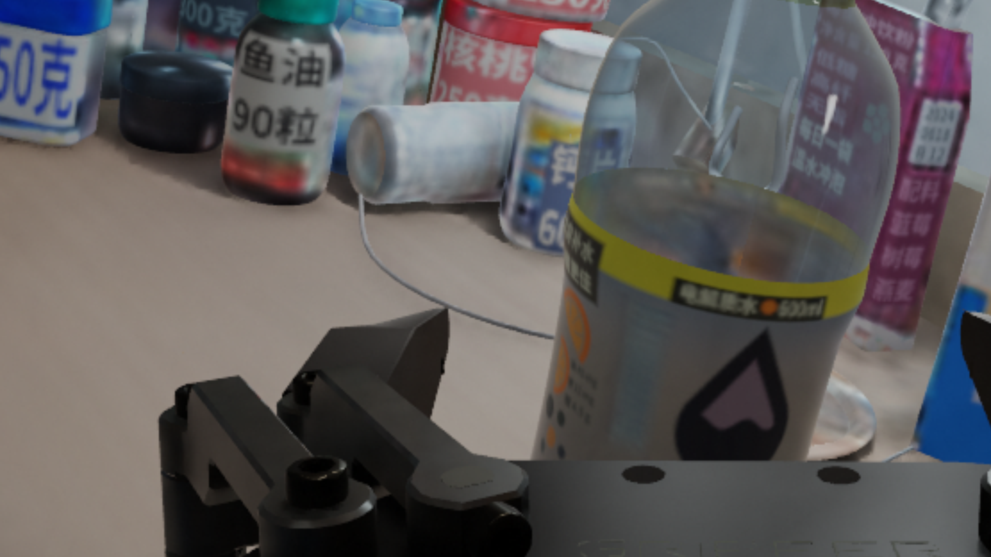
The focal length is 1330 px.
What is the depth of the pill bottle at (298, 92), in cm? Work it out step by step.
Real size ≈ 5.5 cm
Endpoints: (230, 83), (340, 99)
Size in the image = √((340 - 230)² + (99 - 83)²) = 111 px
Distance = focal length × real size / size in the image = 1330 × 5.5 / 111 = 65.9 cm
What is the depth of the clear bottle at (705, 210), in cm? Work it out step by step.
Real size ≈ 6.6 cm
Endpoints: (573, 186), (874, 242)
Size in the image = √((874 - 573)² + (242 - 186)²) = 306 px
Distance = focal length × real size / size in the image = 1330 × 6.6 / 306 = 28.7 cm
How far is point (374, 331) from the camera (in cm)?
19.0
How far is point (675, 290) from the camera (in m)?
0.273
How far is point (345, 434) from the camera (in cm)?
14.2
